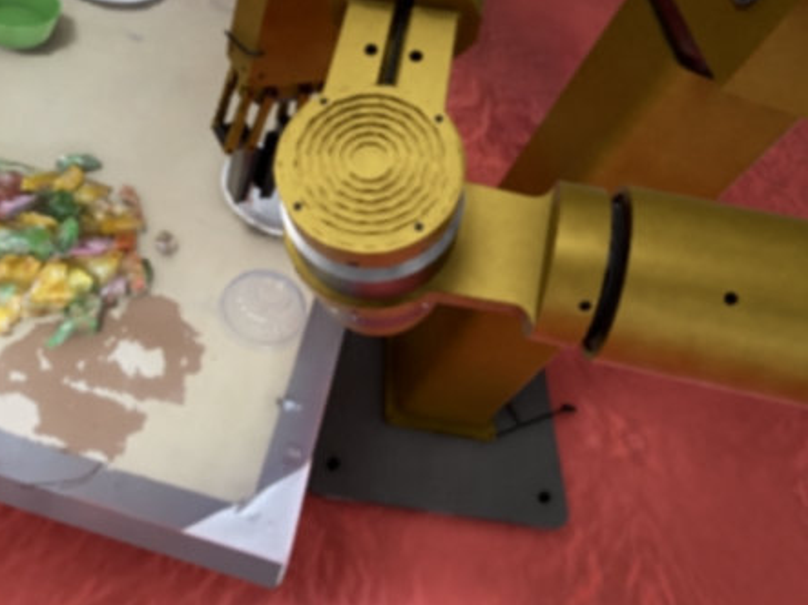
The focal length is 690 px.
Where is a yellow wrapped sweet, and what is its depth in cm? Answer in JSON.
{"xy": [10, 305], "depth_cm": 54.2}
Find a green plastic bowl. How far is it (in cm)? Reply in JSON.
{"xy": [8, 4], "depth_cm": 76.7}
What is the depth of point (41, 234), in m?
0.582
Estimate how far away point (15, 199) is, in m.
0.599
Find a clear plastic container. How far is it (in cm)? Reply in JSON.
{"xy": [272, 290], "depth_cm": 61.1}
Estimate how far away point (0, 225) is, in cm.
58.7
